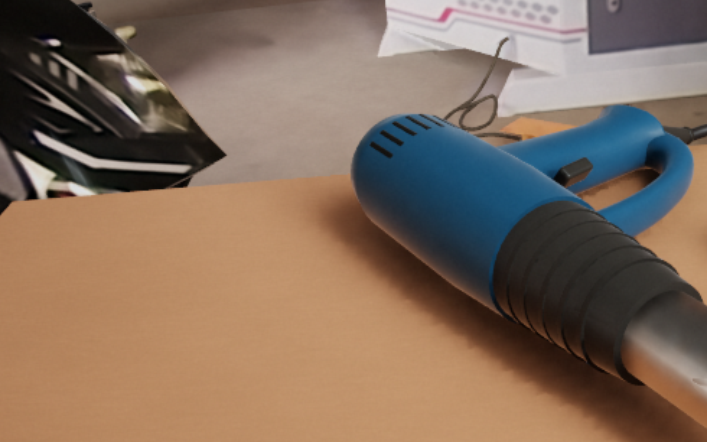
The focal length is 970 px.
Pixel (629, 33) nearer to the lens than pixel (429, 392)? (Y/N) N
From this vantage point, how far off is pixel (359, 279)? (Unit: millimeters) 506
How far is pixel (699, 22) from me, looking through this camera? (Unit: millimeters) 2615
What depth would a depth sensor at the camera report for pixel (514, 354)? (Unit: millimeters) 431
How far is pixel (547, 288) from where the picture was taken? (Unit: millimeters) 390
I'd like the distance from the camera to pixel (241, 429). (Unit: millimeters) 408
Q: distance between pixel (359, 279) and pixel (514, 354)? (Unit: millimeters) 105
